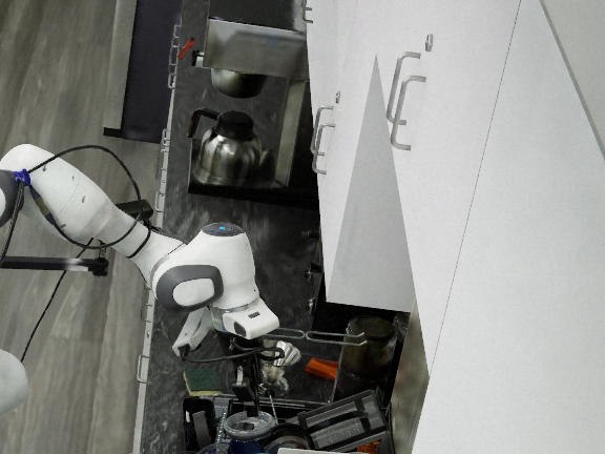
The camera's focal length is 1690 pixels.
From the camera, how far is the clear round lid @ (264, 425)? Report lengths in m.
The clear round lid @ (264, 425) appears at a camera distance of 2.95 metres.
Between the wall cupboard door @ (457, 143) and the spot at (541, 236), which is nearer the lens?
When the spot at (541, 236) and the wall cupboard door @ (457, 143) are compared by distance to the camera, the closer is the spot at (541, 236).
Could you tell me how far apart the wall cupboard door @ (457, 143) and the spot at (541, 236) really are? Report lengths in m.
Going straight from the wall cupboard door @ (457, 143) to the spot at (541, 236) covers 0.47 metres.
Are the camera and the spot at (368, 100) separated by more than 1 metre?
yes
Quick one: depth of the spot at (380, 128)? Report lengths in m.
The distance between the lens and the spot at (380, 128) is 2.84 metres.
